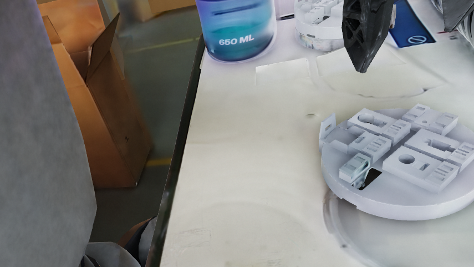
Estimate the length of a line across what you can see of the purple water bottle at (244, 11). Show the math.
Actual size ≈ 8.7 cm
Endpoints: (199, 15), (274, 9)
Size in pixels = √((274 - 199)² + (15 - 9)²) = 75 px
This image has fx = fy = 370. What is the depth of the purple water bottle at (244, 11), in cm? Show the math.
Distance = focal length × actual size / size in pixels = 370 × 8.7 / 75 = 42.9 cm
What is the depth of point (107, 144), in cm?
136.9
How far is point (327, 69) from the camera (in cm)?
38.7
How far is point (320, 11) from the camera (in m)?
0.41
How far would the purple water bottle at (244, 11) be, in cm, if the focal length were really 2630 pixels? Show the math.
Distance = focal length × actual size / size in pixels = 2630 × 8.7 / 75 = 305.1 cm
